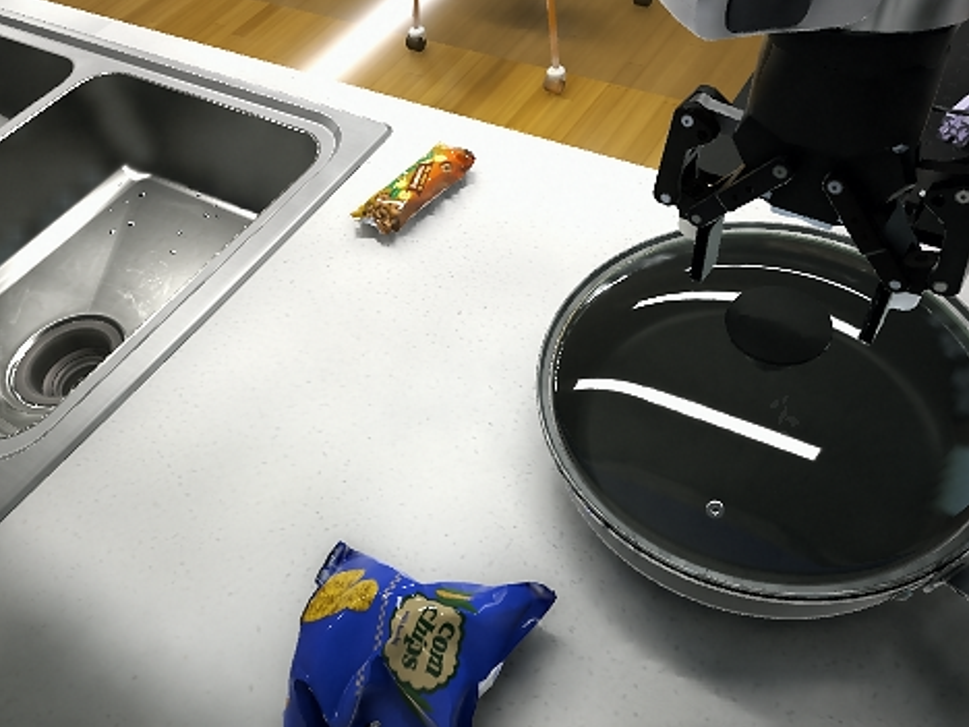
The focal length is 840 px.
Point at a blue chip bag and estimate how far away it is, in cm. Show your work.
Position in the image: (386, 655)
Edges: (298, 631), (498, 673)
Apparent size = √((498 - 298)² + (673 - 631)²) = 204 px
Physical size ≈ 11.3 cm
Depth = focal length · physical size / apparent size = 840 · 11.3 / 204 = 46.5 cm
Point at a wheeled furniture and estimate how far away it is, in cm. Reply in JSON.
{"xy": [558, 71], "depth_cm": 224.9}
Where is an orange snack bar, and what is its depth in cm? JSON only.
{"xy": [427, 177], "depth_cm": 73.1}
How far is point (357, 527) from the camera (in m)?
0.552
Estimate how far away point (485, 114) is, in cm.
227.3
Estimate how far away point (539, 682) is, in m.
0.475
